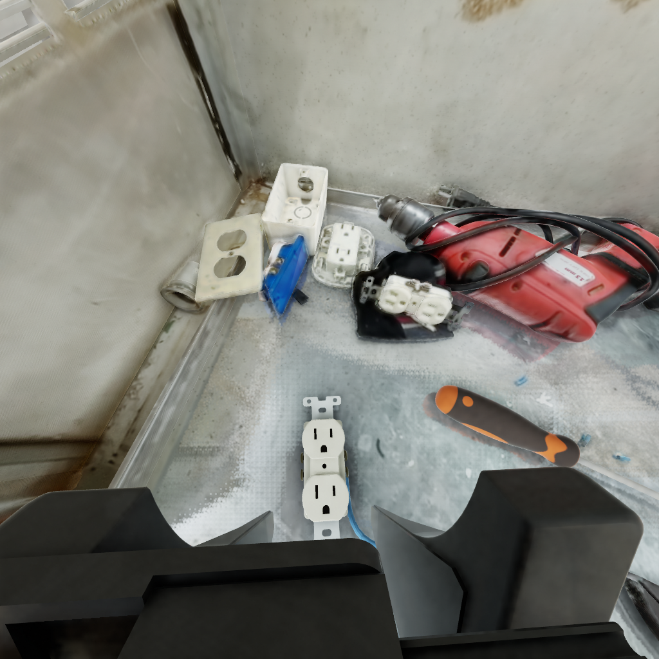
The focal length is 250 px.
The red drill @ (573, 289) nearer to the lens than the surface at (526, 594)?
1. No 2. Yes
1
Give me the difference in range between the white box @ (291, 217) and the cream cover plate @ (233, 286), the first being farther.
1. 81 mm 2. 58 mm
1
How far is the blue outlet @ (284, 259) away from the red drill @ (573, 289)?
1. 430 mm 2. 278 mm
2
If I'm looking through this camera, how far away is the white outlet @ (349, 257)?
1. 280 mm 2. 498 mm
1
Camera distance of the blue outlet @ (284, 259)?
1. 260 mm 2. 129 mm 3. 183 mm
1
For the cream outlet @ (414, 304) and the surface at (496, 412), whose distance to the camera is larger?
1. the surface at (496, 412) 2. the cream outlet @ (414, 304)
2
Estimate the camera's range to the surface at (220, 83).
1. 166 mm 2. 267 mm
2
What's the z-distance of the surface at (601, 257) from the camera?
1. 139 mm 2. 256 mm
2
